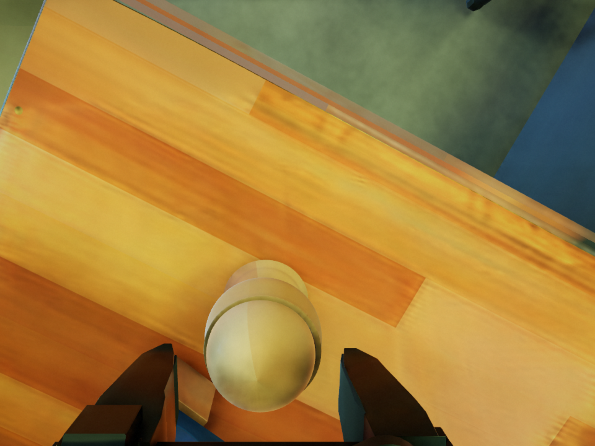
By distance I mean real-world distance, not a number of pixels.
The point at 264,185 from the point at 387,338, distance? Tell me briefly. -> The distance is about 102mm.
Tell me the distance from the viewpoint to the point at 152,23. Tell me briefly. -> About 188mm from the camera.
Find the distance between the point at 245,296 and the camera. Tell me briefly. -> Somewhere near 154mm.
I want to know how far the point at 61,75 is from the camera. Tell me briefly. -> It's roughly 189mm from the lens.
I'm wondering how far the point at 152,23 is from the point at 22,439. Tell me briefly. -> About 229mm.
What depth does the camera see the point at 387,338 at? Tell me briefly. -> Maybe 219mm.
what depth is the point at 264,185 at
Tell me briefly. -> The point at 264,185 sits about 203mm away.
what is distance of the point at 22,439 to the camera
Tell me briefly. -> The point at 22,439 sits about 218mm away.
